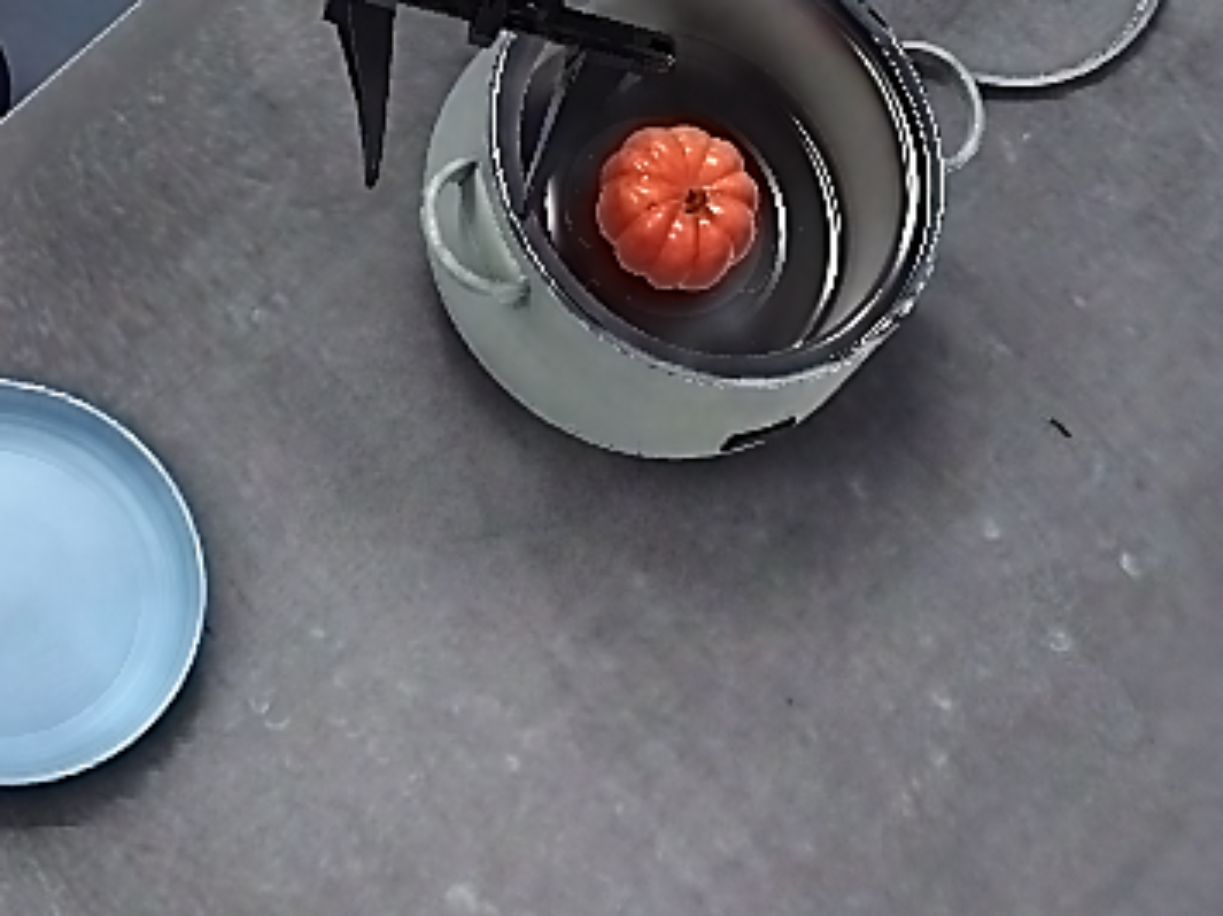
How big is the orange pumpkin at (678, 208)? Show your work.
Real size ≈ 8.1 cm
Endpoints: (595, 208), (757, 208)
Size in pixels = 757 - 595 = 162 px
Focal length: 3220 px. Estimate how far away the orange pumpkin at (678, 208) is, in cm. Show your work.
Distance = focal length · real size / size in pixels = 3220 · 8.1 / 162 = 161.0 cm
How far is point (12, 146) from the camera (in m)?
1.589
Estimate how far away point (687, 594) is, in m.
1.664
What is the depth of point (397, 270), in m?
1.645
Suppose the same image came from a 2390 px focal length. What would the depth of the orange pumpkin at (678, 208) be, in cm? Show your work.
Distance = focal length · real size / size in pixels = 2390 · 8.1 / 162 = 119.5 cm
